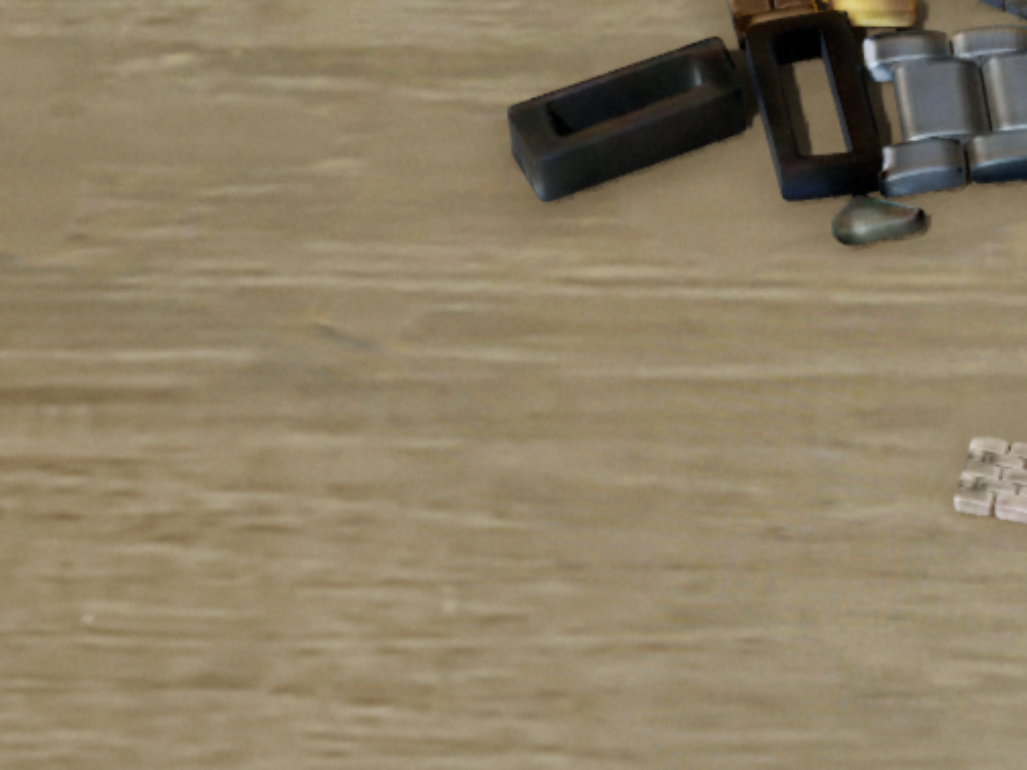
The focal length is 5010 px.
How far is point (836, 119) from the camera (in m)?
0.554
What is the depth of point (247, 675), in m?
0.494
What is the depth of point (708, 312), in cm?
53.1
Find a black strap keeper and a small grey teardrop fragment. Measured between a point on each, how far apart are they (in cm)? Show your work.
Black strap keeper: pixel (577, 149), depth: about 54.2 cm
Small grey teardrop fragment: pixel (858, 225), depth: about 53.6 cm
Offset across the image: about 3.1 cm
Depth offset = 54.2 - 53.6 = 0.6 cm
Straight-line distance = sqrt(offset across the image^2 + depth offset^2) = sqrt(3.1^2 + 0.6^2) = 3.2 cm
